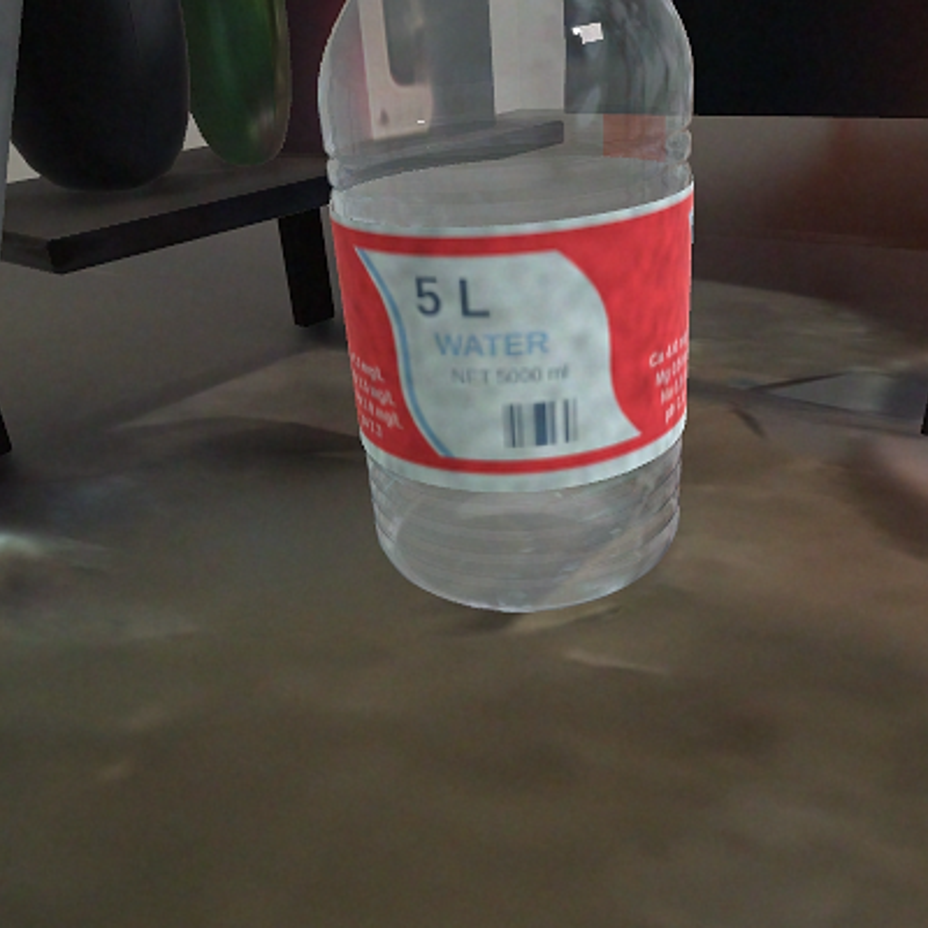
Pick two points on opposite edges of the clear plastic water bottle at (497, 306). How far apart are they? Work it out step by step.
Physical size: about 15.3 cm
Opposite edges: (343, 306), (689, 306)
Apparent size = 689 - 343 = 346 px
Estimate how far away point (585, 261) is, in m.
0.36
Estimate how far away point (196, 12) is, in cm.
57.4
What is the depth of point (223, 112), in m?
0.60
